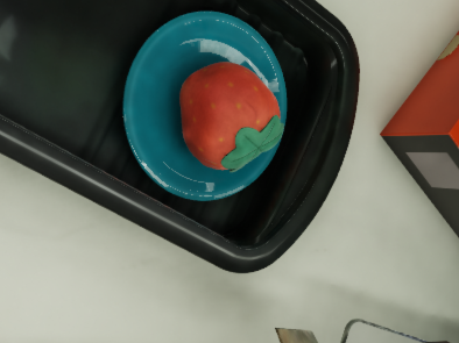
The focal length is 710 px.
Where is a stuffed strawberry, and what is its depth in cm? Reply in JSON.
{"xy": [219, 122], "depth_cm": 34.2}
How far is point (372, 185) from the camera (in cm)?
44.9
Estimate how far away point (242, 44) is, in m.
0.38
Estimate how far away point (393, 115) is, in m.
0.45
